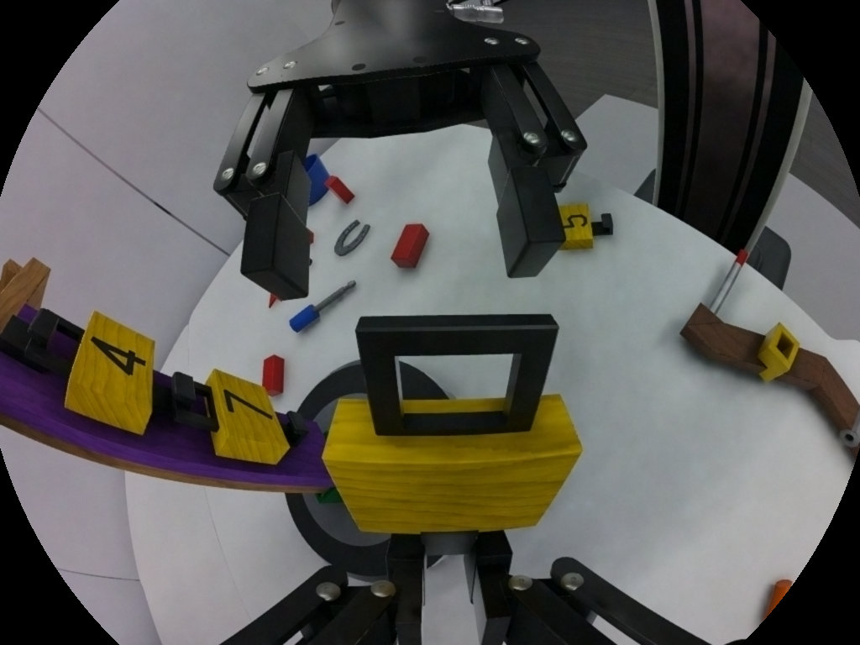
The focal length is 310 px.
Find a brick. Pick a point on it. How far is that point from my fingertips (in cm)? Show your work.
Where the fingertips would meet: pixel (446, 538), depth ≈ 6.7 cm
Brick: pixel (411, 247), depth ≈ 26.3 cm
Forward = object depth − fingertip depth = 26.3 − 6.7 = 19.6 cm
Right of the fingertips ≈ -2.1 cm
Down from the fingertips ≈ -12.2 cm
Distance = √(forward² + right² + down²) = √(19.6² + (-2.1)² + (-12.2)²) = 23.2 cm
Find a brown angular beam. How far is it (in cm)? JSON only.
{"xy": [740, 349], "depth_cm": 11.2}
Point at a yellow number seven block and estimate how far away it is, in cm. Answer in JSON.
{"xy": [240, 432], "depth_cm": 8.8}
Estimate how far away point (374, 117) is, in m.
0.077
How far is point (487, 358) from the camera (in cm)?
20.8
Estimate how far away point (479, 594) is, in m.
0.044
